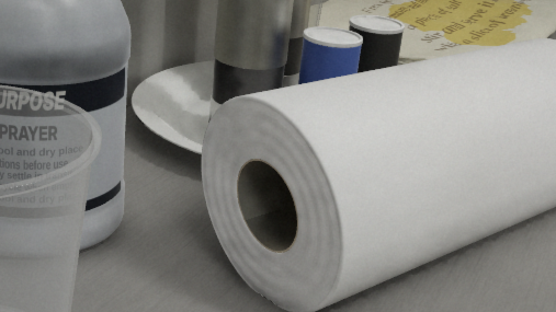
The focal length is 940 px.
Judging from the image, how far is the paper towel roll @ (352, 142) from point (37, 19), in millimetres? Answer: Close to 163 millimeters.
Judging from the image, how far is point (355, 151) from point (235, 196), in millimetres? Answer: Close to 73 millimeters.
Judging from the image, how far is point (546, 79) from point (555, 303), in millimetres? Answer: Close to 148 millimeters.
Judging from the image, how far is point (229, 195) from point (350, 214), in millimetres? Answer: Close to 78 millimeters.
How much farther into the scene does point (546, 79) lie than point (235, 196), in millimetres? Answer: It's 95 millimeters farther away.
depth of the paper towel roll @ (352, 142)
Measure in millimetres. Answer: Close to 456 millimeters.
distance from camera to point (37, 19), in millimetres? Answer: Around 453 millimeters.
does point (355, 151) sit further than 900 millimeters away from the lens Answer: no
